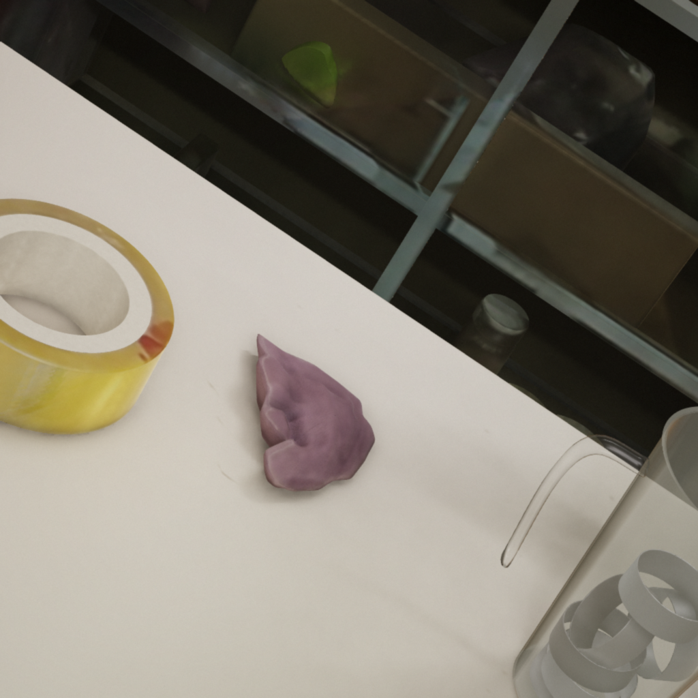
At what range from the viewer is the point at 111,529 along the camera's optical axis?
94.7 cm

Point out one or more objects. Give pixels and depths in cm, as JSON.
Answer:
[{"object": "yellow tape roll", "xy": [97, 297], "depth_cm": 103.3}]

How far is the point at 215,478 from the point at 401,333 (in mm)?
216

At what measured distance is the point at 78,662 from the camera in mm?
876

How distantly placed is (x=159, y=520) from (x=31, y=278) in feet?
0.537

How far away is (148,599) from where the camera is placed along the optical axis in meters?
0.924

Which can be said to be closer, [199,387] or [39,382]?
[39,382]

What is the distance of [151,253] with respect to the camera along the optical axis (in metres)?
1.126

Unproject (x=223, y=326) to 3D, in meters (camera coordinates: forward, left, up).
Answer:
(1.107, 0.073, 0.013)

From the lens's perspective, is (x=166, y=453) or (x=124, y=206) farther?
(x=124, y=206)

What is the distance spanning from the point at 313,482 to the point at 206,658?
0.146m

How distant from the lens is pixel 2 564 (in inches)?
35.37

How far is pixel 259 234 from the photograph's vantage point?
46.89 inches

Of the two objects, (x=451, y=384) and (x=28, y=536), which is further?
(x=451, y=384)

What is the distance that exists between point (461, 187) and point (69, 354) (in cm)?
100.7

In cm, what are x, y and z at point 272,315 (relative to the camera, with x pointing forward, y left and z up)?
(113.6, 4.6, 2.0)

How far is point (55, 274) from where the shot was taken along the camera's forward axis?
1037 millimetres

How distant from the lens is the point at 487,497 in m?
1.102
